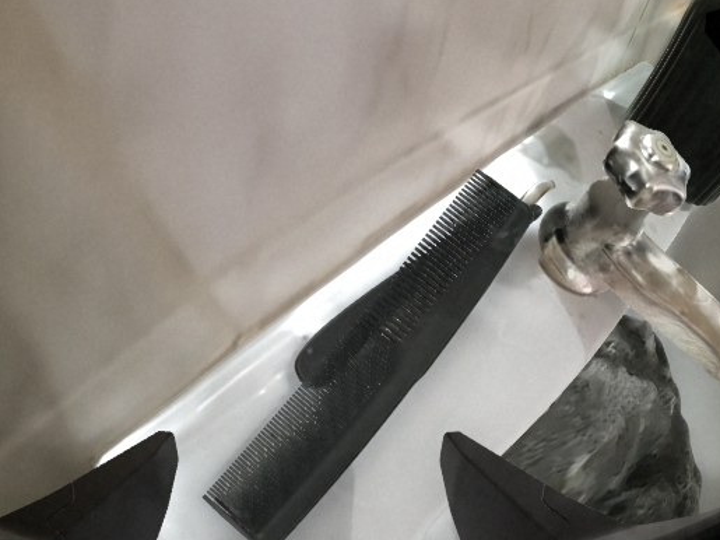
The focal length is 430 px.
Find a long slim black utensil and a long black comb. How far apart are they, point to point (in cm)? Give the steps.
Long slim black utensil: at (323, 342), depth ≈ 15.3 cm
Long black comb: at (263, 497), depth ≈ 13.6 cm
Gap across the image ≈ 5.6 cm
Depth gap = 15.3 - 13.6 = 1.7 cm
Straight-line distance = √(gap across the image² + depth gap²) = √(5.6² + 1.7²) = 5.9 cm
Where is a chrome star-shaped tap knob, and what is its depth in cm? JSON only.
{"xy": [635, 147], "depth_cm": 10.6}
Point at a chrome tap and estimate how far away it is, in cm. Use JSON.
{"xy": [639, 273], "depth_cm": 13.2}
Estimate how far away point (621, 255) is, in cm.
13.6
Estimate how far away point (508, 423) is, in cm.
14.5
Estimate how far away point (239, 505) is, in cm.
13.5
